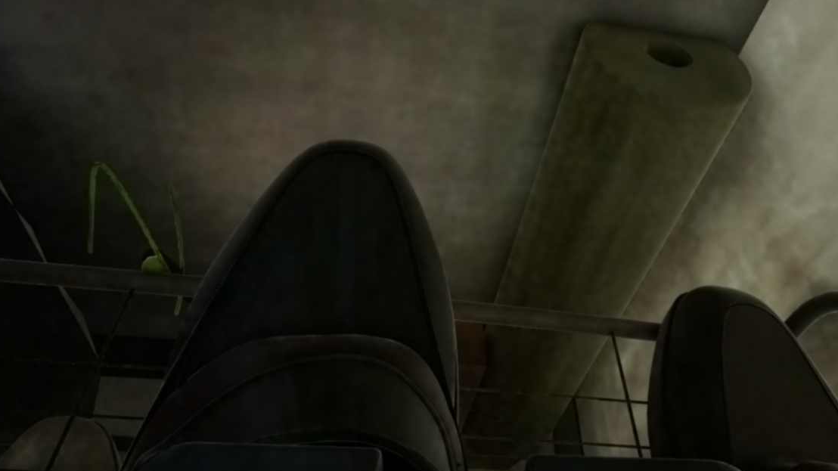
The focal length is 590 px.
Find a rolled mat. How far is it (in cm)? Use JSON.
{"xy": [644, 144], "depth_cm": 45.4}
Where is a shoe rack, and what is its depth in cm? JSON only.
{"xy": [79, 273], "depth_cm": 32.8}
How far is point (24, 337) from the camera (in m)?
0.55
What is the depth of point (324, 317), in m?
0.20
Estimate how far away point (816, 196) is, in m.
0.41
